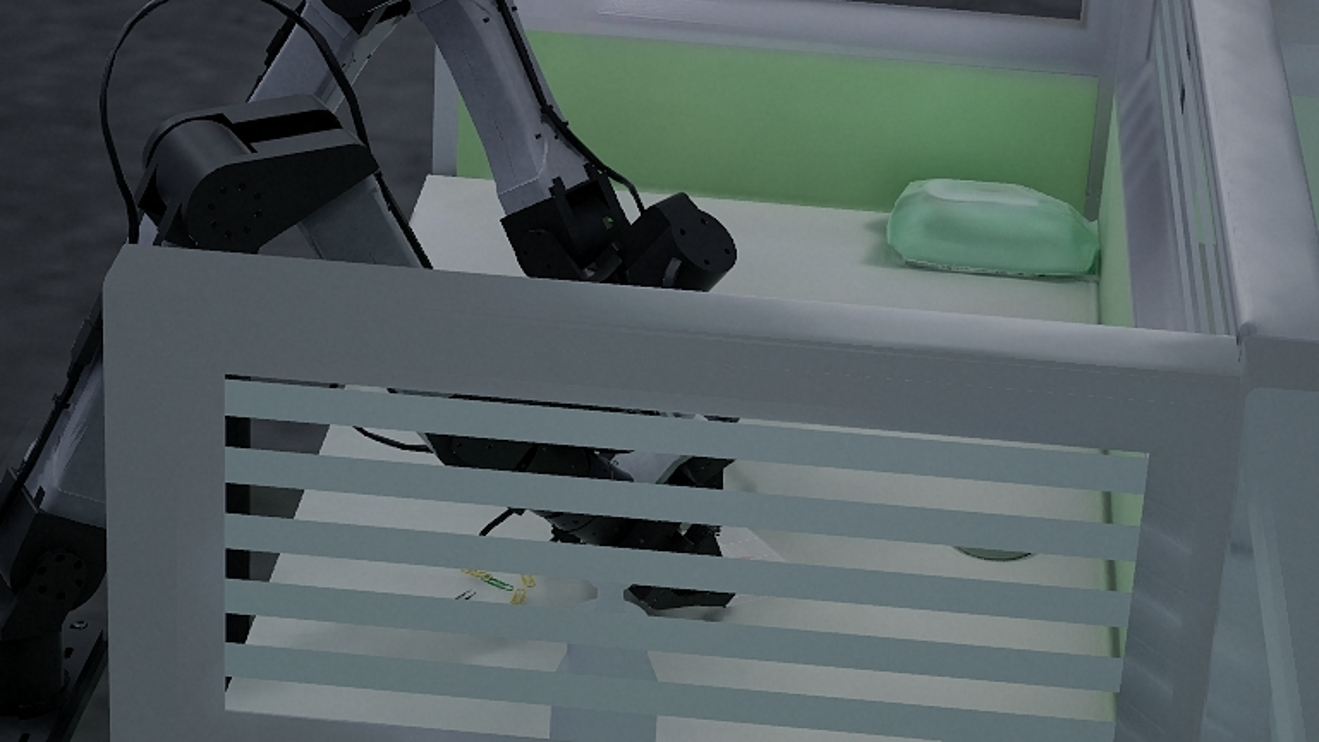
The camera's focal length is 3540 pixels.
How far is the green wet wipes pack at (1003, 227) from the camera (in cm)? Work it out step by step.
Physical size ≈ 17.9 cm
Endpoints: (890, 217), (1097, 236)
Size in pixels = √((1097 − 890)² + (236 − 217)²) = 208 px
Depth = focal length × physical size ÷ size in pixels = 3540 × 17.9 ÷ 208 = 304.6 cm
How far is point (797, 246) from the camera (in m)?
3.068
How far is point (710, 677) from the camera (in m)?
2.404
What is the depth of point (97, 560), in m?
2.253
